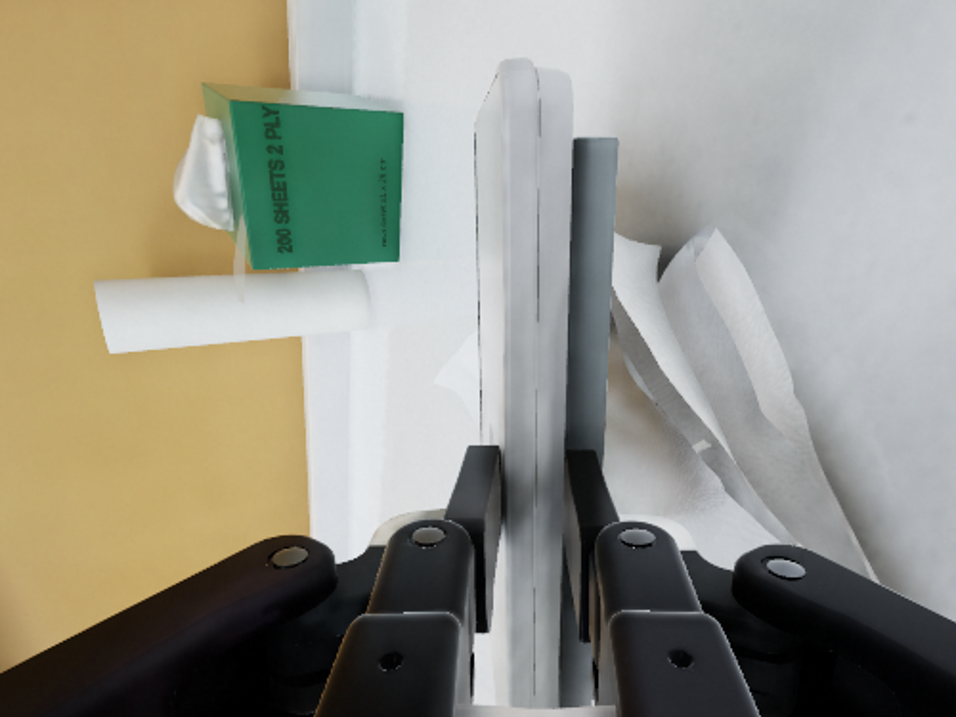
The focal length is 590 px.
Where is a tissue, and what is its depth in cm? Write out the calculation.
Pixel: (207, 188)
Opposite edges: (203, 117), (203, 225)
Size in pixels = 225 − 117 = 108 px
Real size ≈ 7.5 cm
Distance = focal length × real size / size in pixels = 590 × 7.5 / 108 = 41.0 cm
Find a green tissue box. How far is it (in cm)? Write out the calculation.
Pixel: (331, 209)
Opposite edges: (231, 191), (403, 162)
Size in pixels = √((403 − 231)² + (191 − 162)²) = 174 px
Real size ≈ 12.2 cm
Distance = focal length × real size / size in pixels = 590 × 12.2 / 174 = 41.4 cm
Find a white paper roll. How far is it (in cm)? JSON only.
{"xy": [138, 318], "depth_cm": 46.8}
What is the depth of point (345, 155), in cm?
41.7
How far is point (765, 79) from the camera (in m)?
0.18
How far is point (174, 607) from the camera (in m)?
0.07
